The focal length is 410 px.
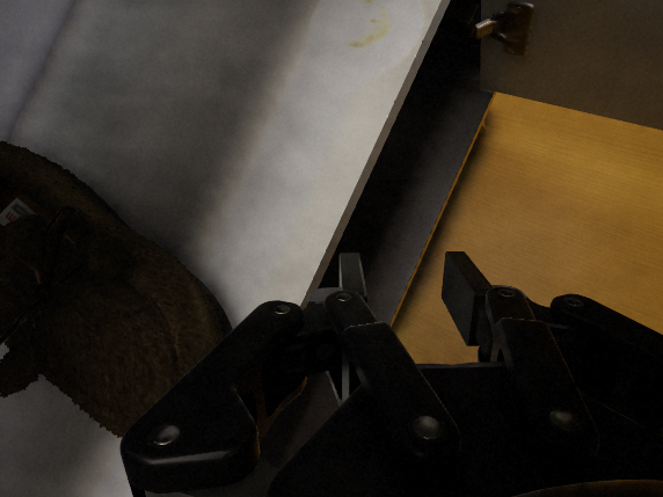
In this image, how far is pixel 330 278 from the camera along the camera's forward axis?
0.46m

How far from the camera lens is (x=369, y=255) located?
0.45 m

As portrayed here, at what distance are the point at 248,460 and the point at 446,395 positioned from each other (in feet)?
0.14

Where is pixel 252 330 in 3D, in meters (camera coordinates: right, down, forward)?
(-0.021, 0.022, 0.112)

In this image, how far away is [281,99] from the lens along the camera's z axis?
0.27 metres

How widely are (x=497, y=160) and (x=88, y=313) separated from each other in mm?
497

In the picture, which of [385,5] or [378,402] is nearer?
[378,402]

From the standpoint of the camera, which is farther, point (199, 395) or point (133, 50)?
point (133, 50)

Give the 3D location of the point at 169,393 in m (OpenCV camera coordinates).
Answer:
(-0.034, 0.031, 0.090)

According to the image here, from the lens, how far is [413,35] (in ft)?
0.81

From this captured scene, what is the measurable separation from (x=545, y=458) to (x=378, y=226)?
381mm

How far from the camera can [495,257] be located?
1.710ft

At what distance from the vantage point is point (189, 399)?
88mm

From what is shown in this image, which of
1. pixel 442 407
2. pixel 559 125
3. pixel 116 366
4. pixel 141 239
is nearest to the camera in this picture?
pixel 442 407

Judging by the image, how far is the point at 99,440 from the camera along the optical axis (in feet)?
0.91

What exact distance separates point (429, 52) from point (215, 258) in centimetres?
34.7

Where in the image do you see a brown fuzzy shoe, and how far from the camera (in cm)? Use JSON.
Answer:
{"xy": [57, 268], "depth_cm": 21.0}

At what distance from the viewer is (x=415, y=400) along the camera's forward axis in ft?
0.26
